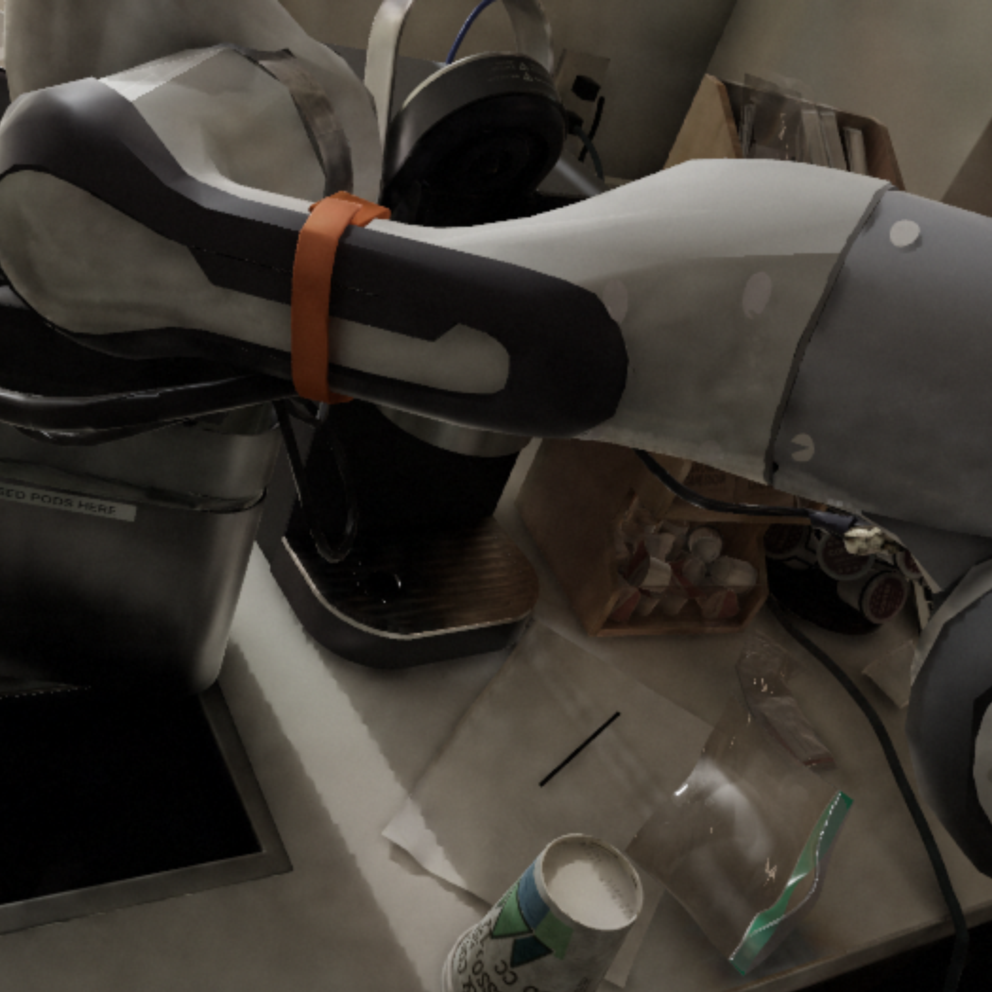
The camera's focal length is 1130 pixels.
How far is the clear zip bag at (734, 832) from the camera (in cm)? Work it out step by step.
Real size ≈ 12.3 cm
Edges: (681, 786), (816, 903)
Apparent size = √((816 - 681)² + (903 - 786)²) = 179 px
Depth = focal length · real size / apparent size = 1130 · 12.3 / 179 = 77.6 cm
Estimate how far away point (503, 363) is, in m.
0.374
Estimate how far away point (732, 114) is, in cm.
80.4
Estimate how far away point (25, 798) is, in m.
0.842
